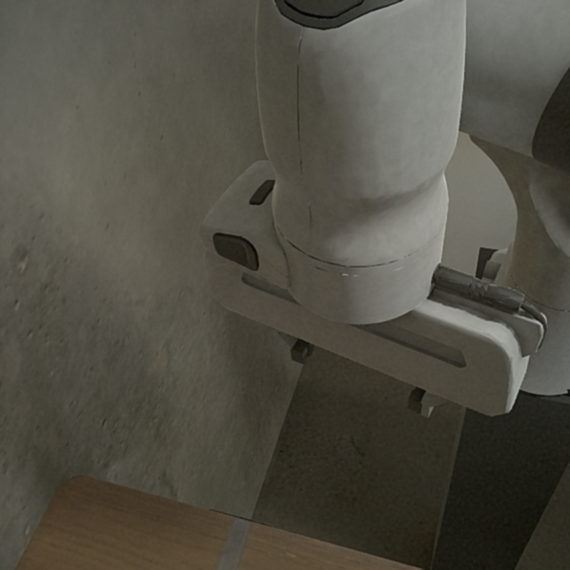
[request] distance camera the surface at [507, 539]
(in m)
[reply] The surface at [507, 539] sits about 1.14 m away.
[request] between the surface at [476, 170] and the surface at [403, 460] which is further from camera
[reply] Farther: the surface at [403, 460]
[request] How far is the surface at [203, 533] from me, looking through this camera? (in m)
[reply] Depth: 0.74 m.
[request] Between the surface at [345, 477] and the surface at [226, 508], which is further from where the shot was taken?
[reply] Farther: the surface at [345, 477]
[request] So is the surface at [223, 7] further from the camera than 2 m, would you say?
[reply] No
